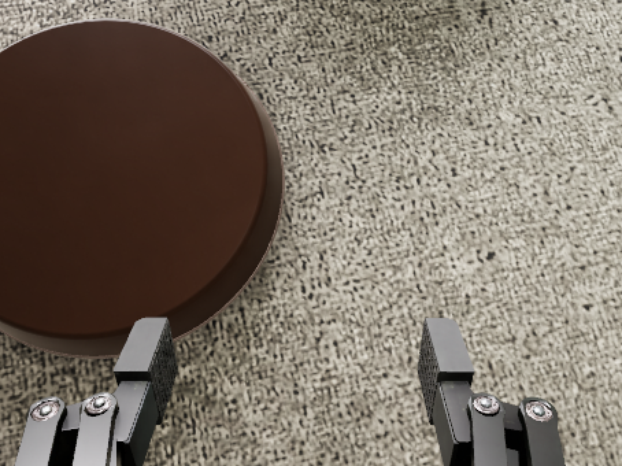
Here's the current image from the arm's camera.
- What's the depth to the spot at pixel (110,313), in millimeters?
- Approx. 201 mm
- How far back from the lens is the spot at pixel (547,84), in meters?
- Approx. 0.258 m
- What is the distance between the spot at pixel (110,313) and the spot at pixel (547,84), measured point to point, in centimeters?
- Approx. 23.1 cm
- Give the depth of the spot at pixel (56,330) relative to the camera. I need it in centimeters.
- Approx. 19.9 cm
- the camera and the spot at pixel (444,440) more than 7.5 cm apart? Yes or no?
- Yes
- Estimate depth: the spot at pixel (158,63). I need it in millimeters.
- Approx. 229 mm
